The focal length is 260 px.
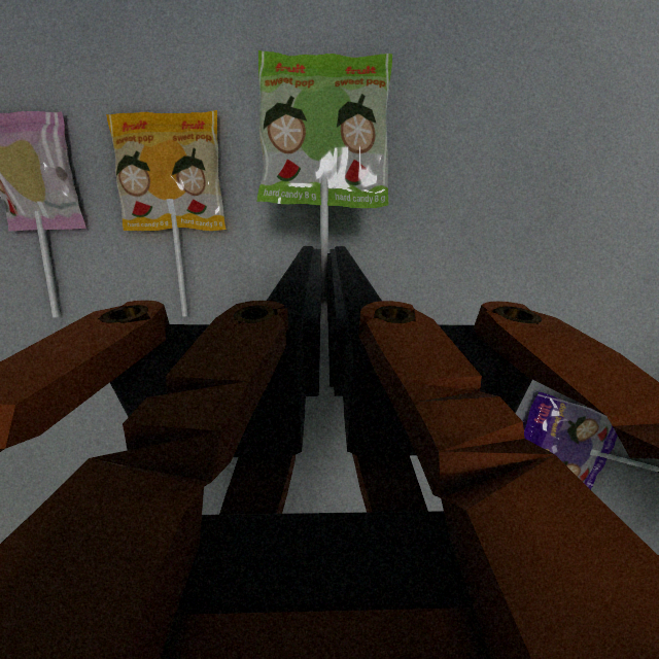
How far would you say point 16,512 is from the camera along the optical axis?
169 mm

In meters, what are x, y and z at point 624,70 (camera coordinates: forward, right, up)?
(0.143, 0.163, 0.143)

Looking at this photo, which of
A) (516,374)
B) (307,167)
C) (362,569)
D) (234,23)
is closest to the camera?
(362,569)

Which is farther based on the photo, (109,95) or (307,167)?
(109,95)

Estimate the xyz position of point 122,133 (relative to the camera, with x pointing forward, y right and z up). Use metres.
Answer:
(0.137, -0.110, 0.104)

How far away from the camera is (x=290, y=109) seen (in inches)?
3.91

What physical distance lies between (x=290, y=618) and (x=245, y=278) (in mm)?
154

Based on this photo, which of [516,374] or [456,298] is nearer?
[516,374]

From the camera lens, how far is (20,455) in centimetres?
16.4

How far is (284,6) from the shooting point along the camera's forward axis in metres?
0.136

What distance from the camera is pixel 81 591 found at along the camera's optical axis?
1.2 centimetres

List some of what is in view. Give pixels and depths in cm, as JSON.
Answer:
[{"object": "green flat wrapped lollipop", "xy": [334, 140], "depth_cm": 10.1}, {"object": "pink flat wrapped lollipop", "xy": [43, 165], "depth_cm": 13.5}, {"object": "orange flat wrapped lollipop", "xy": [162, 160], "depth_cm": 13.7}]

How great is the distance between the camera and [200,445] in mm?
20

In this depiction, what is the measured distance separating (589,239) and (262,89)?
0.635ft

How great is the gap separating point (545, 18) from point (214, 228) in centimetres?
21.2

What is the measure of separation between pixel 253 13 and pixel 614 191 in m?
0.224

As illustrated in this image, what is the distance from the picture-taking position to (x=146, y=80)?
13.9cm

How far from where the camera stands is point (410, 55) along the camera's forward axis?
5.52 inches
